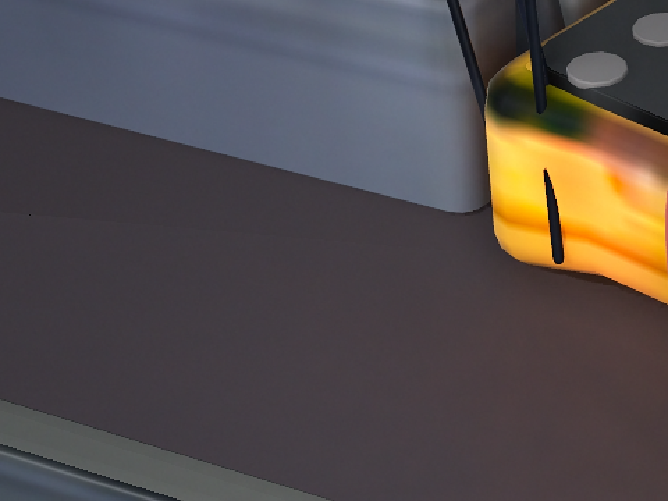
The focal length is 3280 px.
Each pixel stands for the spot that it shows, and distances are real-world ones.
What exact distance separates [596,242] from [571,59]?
36 mm

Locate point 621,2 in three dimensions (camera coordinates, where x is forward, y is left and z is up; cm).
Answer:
(65.2, -5.7, 4.9)

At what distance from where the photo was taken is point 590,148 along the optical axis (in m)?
0.62

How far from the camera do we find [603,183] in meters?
0.63

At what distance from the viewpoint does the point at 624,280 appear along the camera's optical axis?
25.09 inches

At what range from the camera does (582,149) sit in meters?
0.63

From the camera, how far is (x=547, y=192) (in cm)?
63.8

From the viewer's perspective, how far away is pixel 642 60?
63.3 cm

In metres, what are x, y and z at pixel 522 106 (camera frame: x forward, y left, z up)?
(0.635, -0.037, 0.028)

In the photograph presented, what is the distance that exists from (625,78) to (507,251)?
5.0 cm

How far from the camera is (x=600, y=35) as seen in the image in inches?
25.28

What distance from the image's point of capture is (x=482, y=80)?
64.4 centimetres

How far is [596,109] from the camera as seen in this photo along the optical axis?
2.057 feet

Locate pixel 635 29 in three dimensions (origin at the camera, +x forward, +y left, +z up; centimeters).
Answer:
(64.1, -5.9, 4.3)

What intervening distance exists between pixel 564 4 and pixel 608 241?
0.184 feet

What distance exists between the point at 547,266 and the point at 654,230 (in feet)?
0.13

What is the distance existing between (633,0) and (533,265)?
0.06 m

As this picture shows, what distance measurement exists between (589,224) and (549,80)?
0.03m
